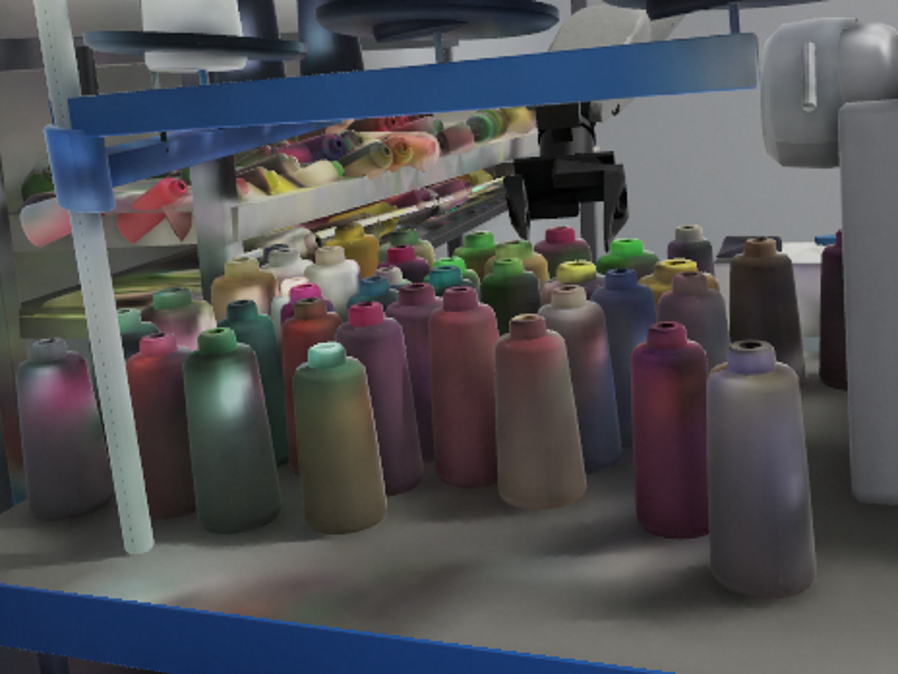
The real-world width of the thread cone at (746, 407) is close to fifty-two millimetres.
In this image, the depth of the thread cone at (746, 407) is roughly five hundred fifty-eight millimetres.
